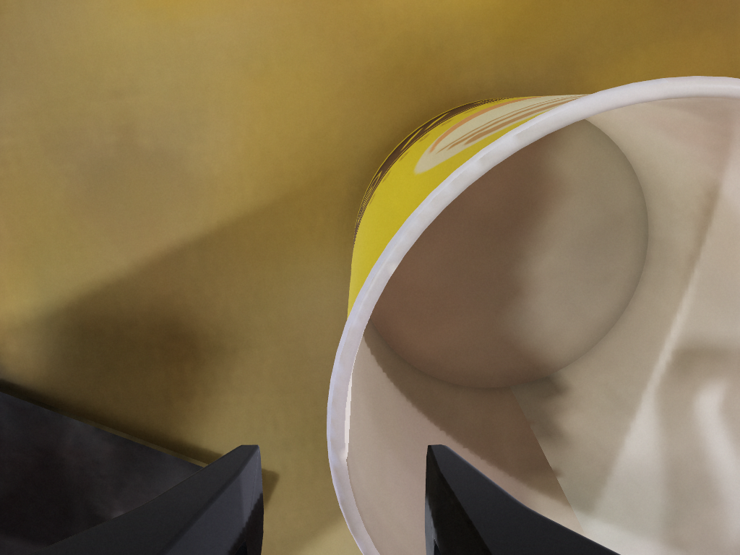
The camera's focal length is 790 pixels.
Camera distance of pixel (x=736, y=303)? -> 0.194 metres
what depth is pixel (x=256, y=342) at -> 0.232 metres
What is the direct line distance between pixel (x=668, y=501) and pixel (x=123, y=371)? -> 0.150 metres
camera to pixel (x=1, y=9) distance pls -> 0.194 metres
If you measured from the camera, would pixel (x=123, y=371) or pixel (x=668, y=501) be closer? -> pixel (x=668, y=501)
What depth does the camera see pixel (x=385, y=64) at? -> 0.210 metres
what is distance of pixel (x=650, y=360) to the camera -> 0.218 metres
